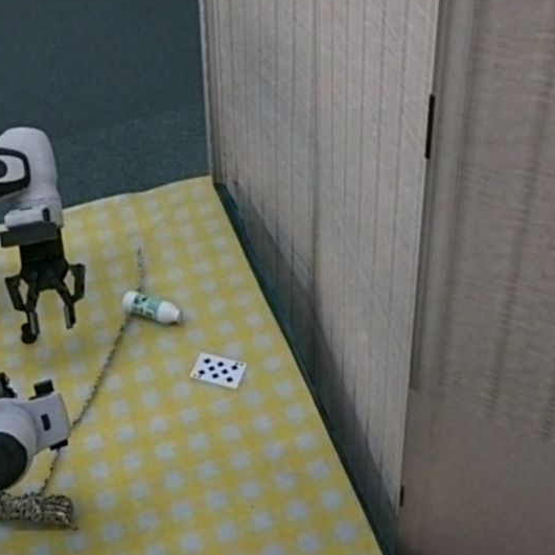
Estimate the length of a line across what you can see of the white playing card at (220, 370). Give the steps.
True size: about 8.5 cm
Edges: (195, 364), (241, 376)
Size in the image = sqrt((241 - 195)^2 + (376 - 364)^2) = 48 px
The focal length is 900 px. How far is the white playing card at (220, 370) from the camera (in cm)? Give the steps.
Distance from the camera = focal length * true size / size in the image = 900 * 8.5 / 48 = 159.4 cm
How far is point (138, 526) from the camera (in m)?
1.38
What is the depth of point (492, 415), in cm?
107.1
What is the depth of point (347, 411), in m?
1.64
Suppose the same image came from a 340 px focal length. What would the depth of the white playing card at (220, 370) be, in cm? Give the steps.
Distance from the camera = focal length * true size / size in the image = 340 * 8.5 / 48 = 60.2 cm
